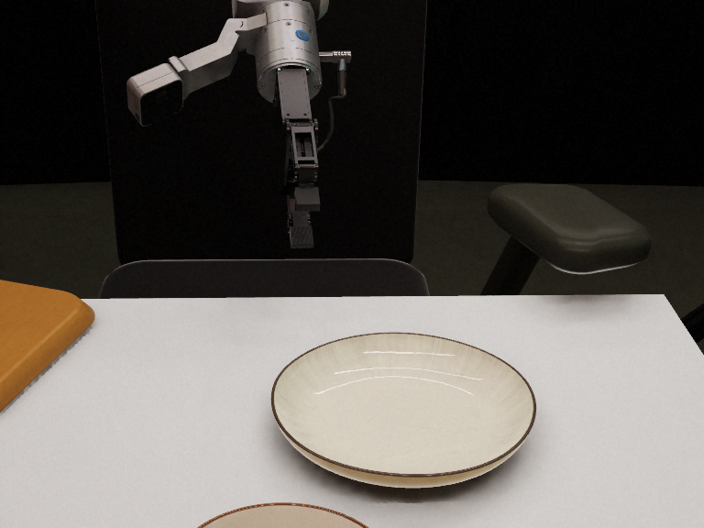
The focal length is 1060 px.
the beige plate seen at column 376, row 393 camera range: 0.8 m.
distance camera to the spot at pixel column 500, row 273: 1.1 m.
measured depth of the spot at pixel column 583, row 312: 0.9 m.
Distance (the beige plate seen at column 376, row 393, the spot at pixel column 500, row 273): 0.4 m.
the spot at pixel column 534, row 91 depth (from camera): 2.7 m.
distance the spot at pixel column 265, row 170 to the spot at pixel column 534, row 91: 1.4 m.
the spot at pixel column 455, row 280 camera depth: 2.3 m.
the spot at pixel column 265, row 170 depth (from camera): 1.4 m.
